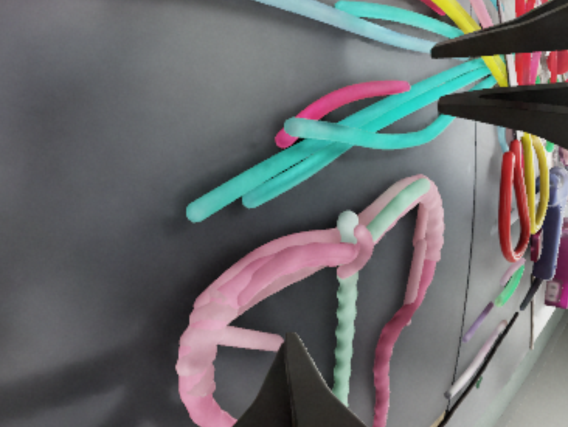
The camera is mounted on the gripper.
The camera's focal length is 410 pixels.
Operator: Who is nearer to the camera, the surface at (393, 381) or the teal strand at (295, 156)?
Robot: the teal strand at (295, 156)
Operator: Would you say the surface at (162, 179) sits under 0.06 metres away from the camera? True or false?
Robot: false
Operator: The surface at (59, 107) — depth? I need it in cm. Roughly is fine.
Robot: 9 centimetres
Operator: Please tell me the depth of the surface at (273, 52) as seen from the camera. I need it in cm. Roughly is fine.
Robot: 13 centimetres
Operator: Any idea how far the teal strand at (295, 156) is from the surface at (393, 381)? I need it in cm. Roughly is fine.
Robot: 16 centimetres
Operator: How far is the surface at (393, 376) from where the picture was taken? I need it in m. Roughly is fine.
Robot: 0.22 metres
